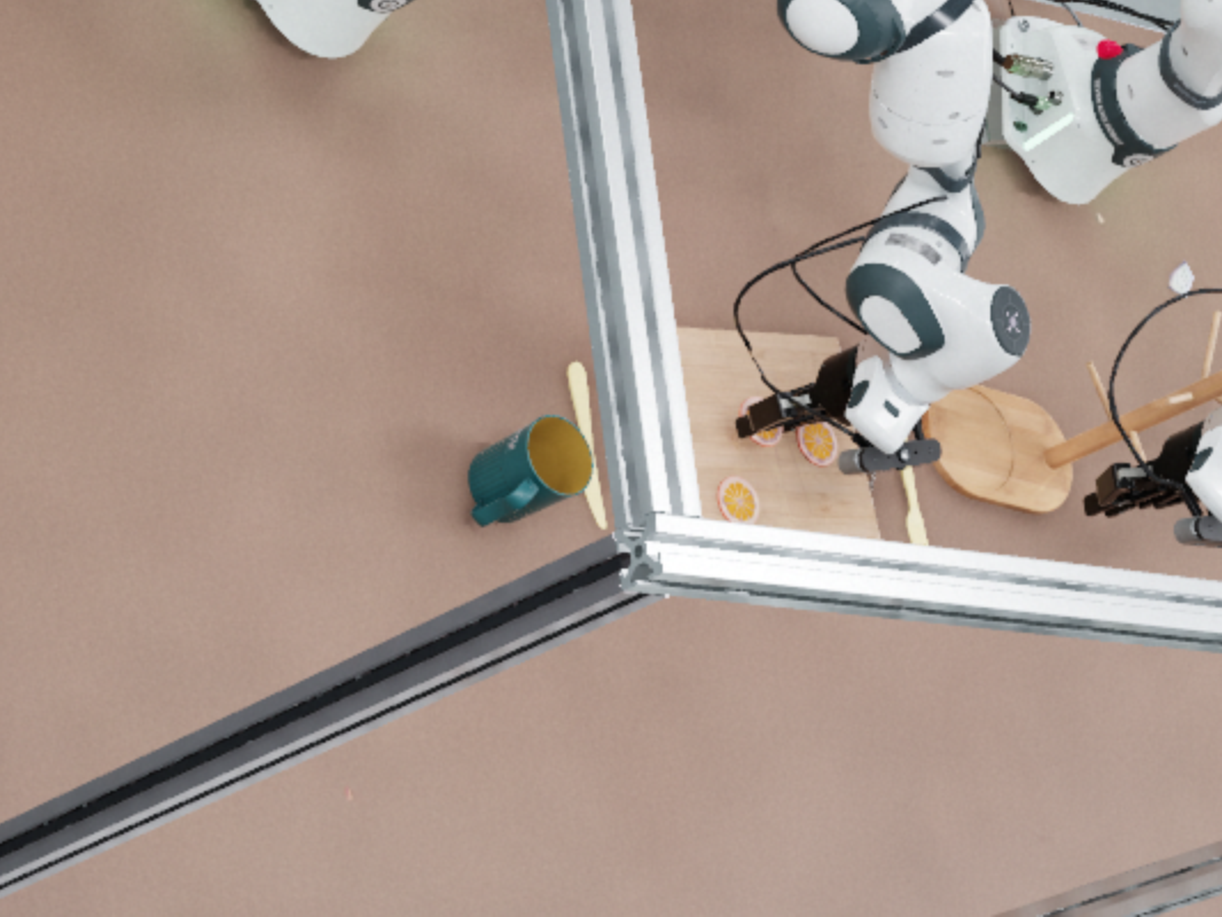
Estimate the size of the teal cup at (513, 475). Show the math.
Real span: about 12.2 cm
Endpoints: (472, 493), (588, 443)
Span in the image = sqrt((588 - 472)^2 + (493 - 443)^2) = 126 px
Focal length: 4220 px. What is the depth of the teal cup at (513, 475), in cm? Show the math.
Distance = focal length * real span / span in the image = 4220 * 12.2 / 126 = 408.6 cm
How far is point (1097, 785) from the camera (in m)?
4.556
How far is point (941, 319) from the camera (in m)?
4.065
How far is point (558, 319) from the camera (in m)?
4.237
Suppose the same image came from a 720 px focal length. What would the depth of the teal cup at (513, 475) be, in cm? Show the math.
Distance = focal length * real span / span in the image = 720 * 12.2 / 126 = 69.7 cm
